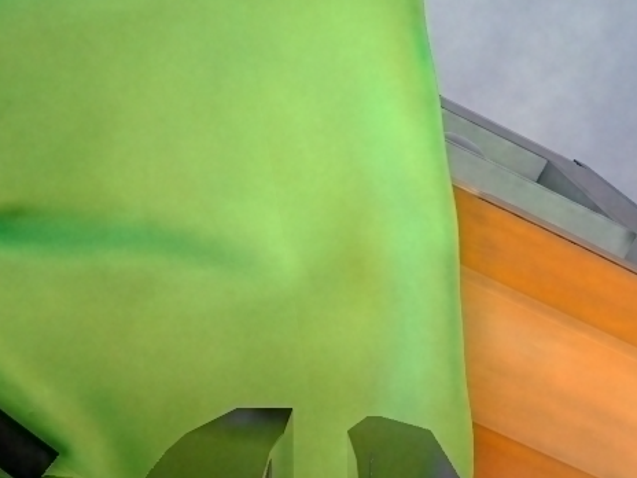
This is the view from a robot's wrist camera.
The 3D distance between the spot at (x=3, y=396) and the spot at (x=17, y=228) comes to 1.5 inches.
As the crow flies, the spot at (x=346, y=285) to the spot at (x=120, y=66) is 2.5 inches.
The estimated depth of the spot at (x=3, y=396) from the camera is 7.9 inches.
